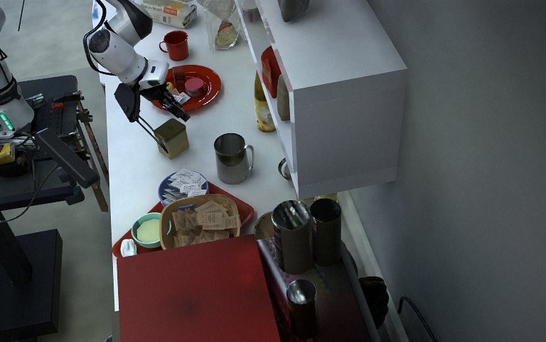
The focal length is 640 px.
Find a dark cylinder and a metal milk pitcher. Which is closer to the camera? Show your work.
Dark cylinder: pixel (329, 229), depth ≈ 103.8 cm
Metal milk pitcher: pixel (229, 165), depth ≈ 186.5 cm
Depths: 103.8 < 186.5
Answer: dark cylinder
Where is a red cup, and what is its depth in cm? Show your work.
Pixel: (181, 52)
Endpoints: (172, 31), (175, 61)
Span in pixels = √((175 - 172)² + (61 - 31)²) = 30 px
Physical span ≈ 11.3 cm
Depth = focal length · physical span / span in pixels = 640 · 11.3 / 30 = 241.1 cm
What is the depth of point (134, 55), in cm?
165.0
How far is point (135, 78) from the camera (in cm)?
167.3
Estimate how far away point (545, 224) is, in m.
0.732
